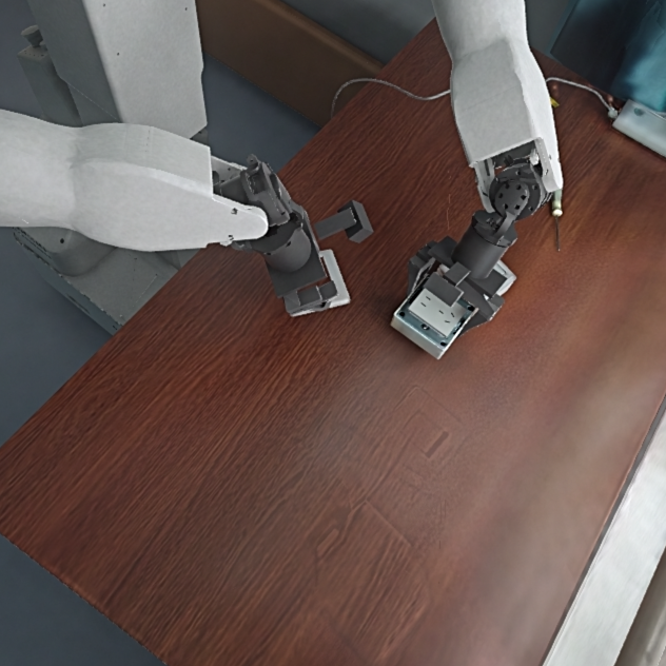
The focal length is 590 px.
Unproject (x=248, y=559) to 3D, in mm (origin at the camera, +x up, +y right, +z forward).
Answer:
(-279, -104, 729)

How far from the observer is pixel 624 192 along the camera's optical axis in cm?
103.4

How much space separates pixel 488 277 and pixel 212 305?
393mm

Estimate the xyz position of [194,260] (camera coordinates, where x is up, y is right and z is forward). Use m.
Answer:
(0.107, -0.206, 0.898)

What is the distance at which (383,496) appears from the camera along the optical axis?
2.543 feet

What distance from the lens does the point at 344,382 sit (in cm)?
83.8

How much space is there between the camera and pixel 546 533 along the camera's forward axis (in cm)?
77.3

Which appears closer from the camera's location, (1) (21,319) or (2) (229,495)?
(2) (229,495)

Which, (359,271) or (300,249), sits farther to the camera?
(359,271)

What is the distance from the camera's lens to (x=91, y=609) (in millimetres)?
1347

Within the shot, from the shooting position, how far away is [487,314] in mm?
763

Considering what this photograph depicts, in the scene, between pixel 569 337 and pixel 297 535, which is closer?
pixel 297 535

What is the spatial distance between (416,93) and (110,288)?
2.692ft

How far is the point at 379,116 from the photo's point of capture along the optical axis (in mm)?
1052

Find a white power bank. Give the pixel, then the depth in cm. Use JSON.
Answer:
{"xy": [635, 117], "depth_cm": 107.9}

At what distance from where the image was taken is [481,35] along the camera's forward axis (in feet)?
2.21

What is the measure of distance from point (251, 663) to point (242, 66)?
1.76m

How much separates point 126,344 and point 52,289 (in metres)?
0.97
